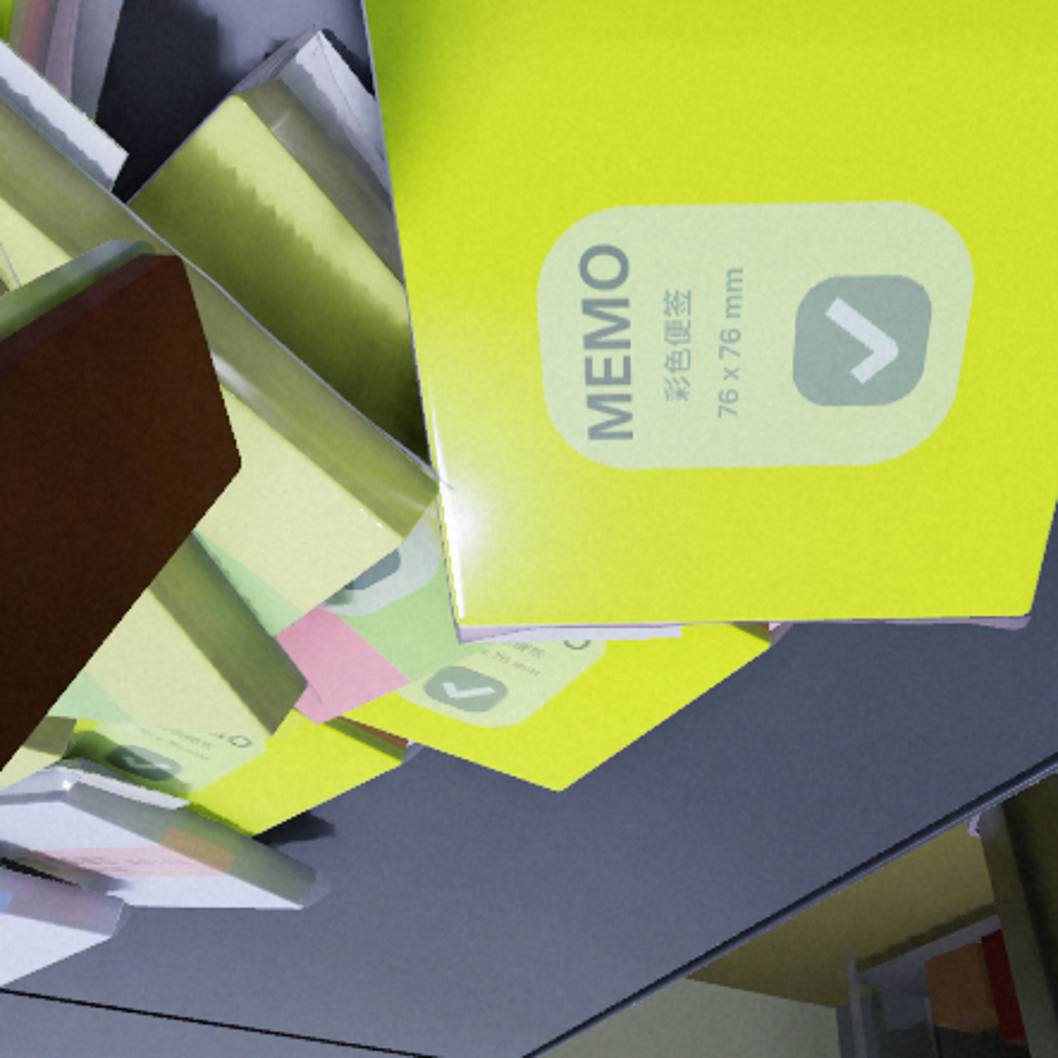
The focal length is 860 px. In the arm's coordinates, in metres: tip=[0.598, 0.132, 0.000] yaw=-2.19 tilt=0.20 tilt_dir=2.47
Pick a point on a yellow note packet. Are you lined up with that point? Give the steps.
Yellow note packet: pixel (605, 149)
Where the gripper would land: (681, 255)
Offset right in the image: about -0.008 m
Offset up in the image: about 0.010 m
Image right, in the arm's axes = (cos(yaw), sin(yaw)) = (cos(-2.19), sin(-2.19)) = (-0.580, -0.814)
Image up, in the arm's axes = (-sin(yaw), cos(yaw)) = (0.814, -0.580)
Move = offset right * image right + offset up * image up = -0.008 * (-0.580, -0.814) + 0.010 * (0.814, -0.580) = (0.013, 0.001) m
New position = tip + move = (0.598, 0.132) + (0.013, 0.001) = (0.611, 0.133) m
Distance to move = sqrt(0.013^2 + 0.001^2) = 0.013 m
Lined up (within 0.02 m)? 0.013 < 0.02, so yes
